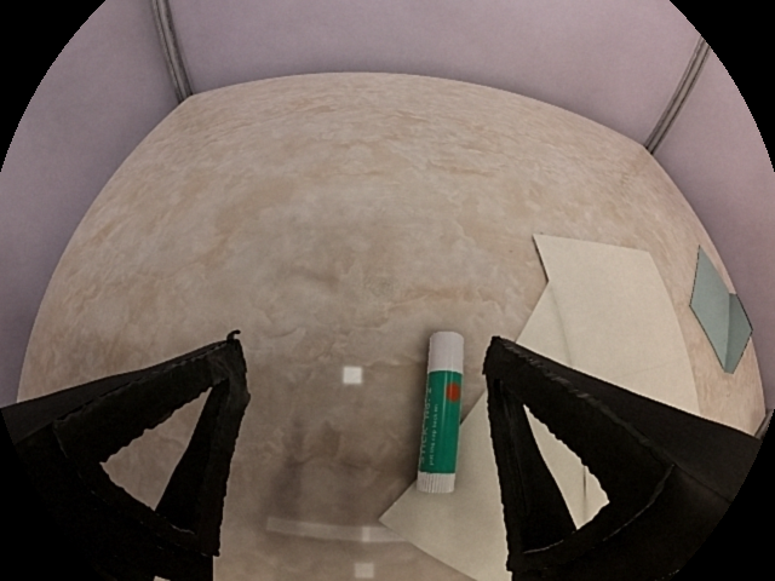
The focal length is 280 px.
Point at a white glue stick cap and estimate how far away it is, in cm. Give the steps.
Position in the image: (448, 350)
Opposite edges: (429, 351), (462, 353)
Apparent size = sqrt((462 - 429)**2 + (353 - 351)**2) = 33 px
Actual size ~ 1.8 cm
Depth = focal length * actual size / apparent size = 280 * 1.8 / 33 = 15.3 cm
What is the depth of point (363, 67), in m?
0.435
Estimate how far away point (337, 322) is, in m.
0.168
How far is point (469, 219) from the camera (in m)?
0.219
